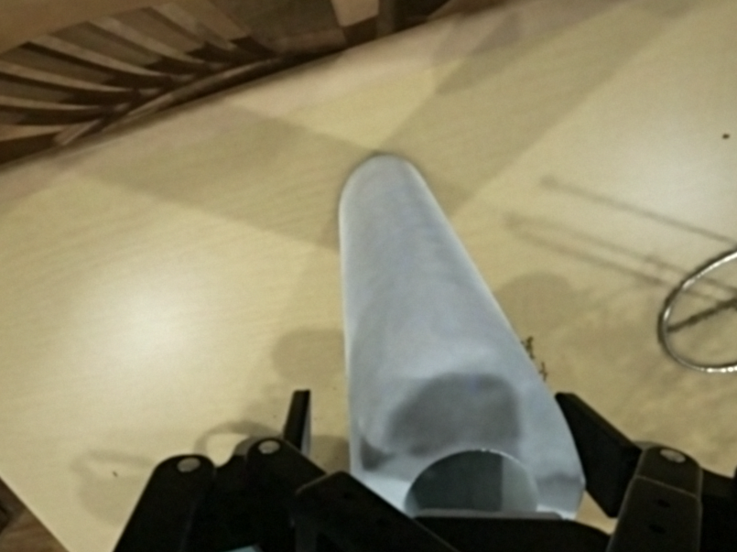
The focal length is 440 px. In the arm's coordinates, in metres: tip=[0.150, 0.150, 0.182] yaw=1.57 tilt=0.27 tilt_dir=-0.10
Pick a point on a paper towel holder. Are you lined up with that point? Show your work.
Paper towel holder: at (664, 331)
Spot straight below the gripper: (386, 213)
Gap right in the image ≈ 0.265 m
Gap up in the image ≈ -0.107 m
Image right, in the arm's axes = (cos(yaw), sin(yaw)) = (cos(1.57), sin(1.57)) = (0.001, 1.000)
Image up, in the arm's axes = (-sin(yaw), cos(yaw)) = (-1.000, 0.001)
Move = gap right × image right + gap up × image up = 0.265 × (0.001, 1.000) + (-0.107) × (-1.000, 0.001) = (0.107, 0.265) m
Target = tip + move = (0.150, 0.150) + (0.107, 0.265) = (0.257, 0.415) m
Length of the move = √(0.107² + 0.265²) = 0.286 m
Lined up (within 0.02 m)? 0.286 ≥ 0.02, so no
